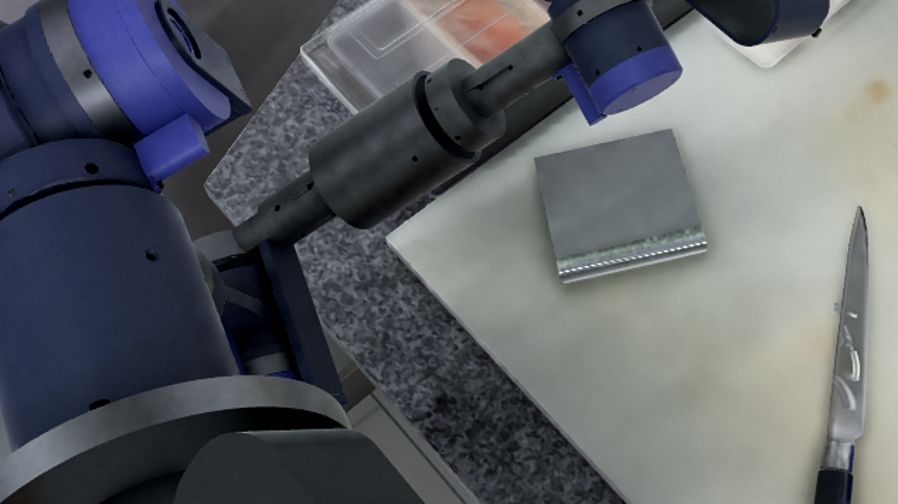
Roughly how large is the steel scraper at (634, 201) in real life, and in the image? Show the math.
Physical size ≈ 11.5 cm
Edge pixels: (548, 221), (689, 189)
Size in the image = √((689 - 548)² + (221 - 189)²) = 145 px
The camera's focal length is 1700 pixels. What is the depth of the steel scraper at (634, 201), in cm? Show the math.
Distance from the camera = focal length · physical size / size in the image = 1700 · 11.5 / 145 = 134.8 cm
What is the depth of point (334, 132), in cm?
114.6
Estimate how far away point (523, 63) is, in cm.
109.0
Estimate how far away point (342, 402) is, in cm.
115.6
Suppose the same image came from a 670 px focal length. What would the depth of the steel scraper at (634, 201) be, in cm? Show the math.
Distance from the camera = focal length · physical size / size in the image = 670 · 11.5 / 145 = 53.1 cm
